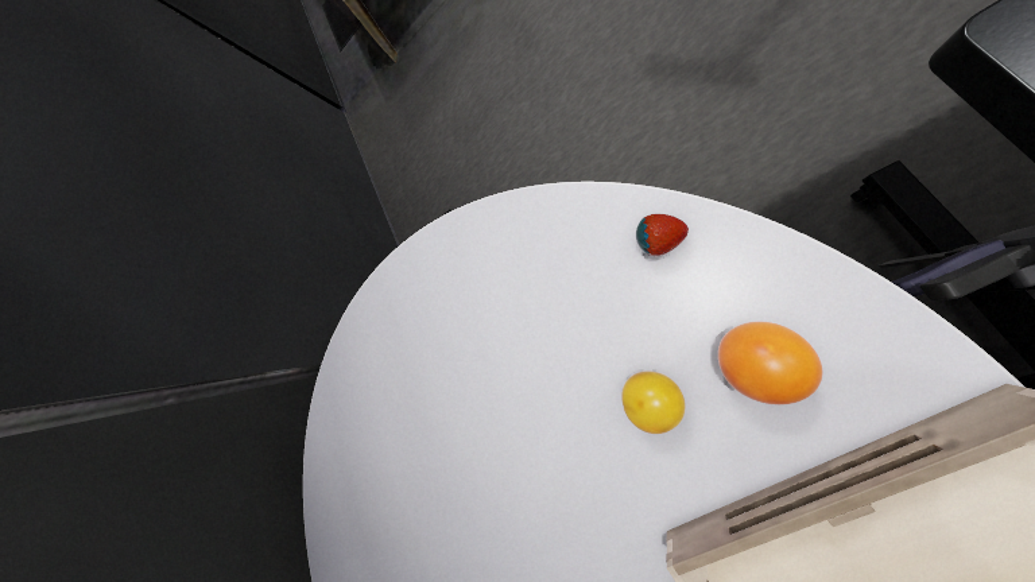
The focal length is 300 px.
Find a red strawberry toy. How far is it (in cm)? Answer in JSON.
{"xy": [652, 240], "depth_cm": 31.0}
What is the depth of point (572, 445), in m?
0.376
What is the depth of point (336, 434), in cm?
57.9
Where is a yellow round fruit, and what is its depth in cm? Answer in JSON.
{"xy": [650, 410], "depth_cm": 28.8}
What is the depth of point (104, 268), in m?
0.661
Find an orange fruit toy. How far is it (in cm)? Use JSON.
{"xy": [776, 356], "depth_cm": 24.1}
